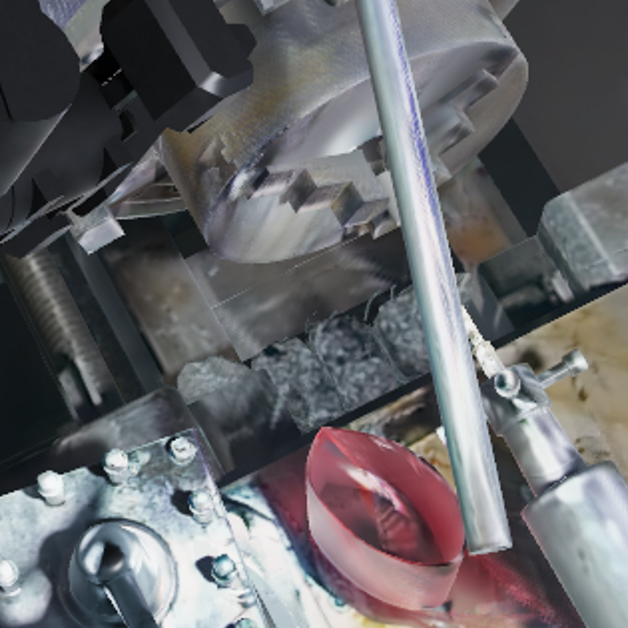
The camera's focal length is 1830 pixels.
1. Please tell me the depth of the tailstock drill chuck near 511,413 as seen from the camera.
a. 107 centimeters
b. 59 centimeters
a.
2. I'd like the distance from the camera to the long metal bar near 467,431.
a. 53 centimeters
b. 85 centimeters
b.
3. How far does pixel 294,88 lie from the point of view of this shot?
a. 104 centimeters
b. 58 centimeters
a.
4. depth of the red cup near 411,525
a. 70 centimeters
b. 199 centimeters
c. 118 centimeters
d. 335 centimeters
c.
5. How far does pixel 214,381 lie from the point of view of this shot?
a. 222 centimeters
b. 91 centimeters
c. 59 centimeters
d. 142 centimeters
d.
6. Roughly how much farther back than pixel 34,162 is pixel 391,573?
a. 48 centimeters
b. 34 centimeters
b.
